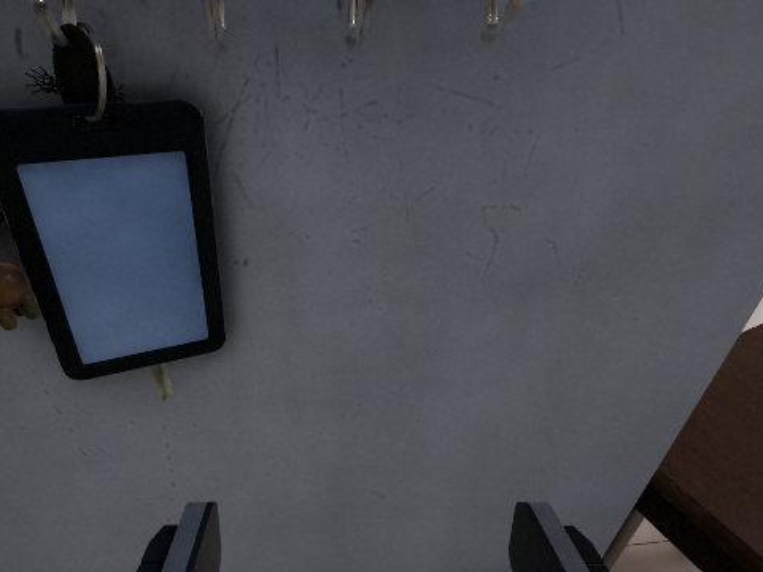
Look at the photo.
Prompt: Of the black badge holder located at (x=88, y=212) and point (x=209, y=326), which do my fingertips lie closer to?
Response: It's point (x=209, y=326).

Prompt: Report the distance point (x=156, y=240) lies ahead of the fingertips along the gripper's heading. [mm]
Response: Still 77 millimetres.

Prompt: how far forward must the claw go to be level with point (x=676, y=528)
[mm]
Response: Around 187 millimetres to go.

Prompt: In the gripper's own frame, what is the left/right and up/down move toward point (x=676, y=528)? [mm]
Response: Shift 258 millimetres to the right and 195 millimetres down.

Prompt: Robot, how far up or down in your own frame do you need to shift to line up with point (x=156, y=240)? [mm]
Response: I'd say 58 millimetres up.

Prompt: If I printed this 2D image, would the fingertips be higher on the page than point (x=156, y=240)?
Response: No.

